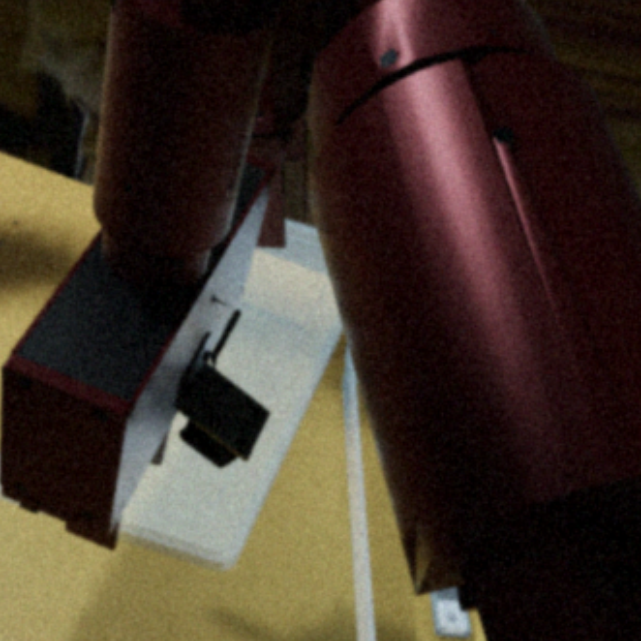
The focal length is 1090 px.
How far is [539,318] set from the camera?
0.616ft

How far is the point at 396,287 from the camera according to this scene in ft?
0.670

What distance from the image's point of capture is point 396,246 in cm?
20.7

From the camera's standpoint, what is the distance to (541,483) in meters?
0.174

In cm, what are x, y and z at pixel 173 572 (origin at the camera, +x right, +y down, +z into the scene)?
(-7.8, 13.4, 57.1)

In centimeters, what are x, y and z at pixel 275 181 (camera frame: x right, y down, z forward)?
(-2.6, -8.1, 64.8)

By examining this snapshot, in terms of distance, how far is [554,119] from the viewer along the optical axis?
8.38 inches

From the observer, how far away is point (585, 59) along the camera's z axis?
4.003 feet

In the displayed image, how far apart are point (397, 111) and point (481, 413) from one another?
0.218 feet

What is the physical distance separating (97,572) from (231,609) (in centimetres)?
7.3

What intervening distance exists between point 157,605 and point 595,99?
40.0 centimetres

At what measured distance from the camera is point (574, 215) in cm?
20.0

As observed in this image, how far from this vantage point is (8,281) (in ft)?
2.466

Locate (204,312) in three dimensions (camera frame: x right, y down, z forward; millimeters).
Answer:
(-43, -3, 402)

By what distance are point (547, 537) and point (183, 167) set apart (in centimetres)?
19.0

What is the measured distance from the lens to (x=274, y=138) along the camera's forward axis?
0.618 m
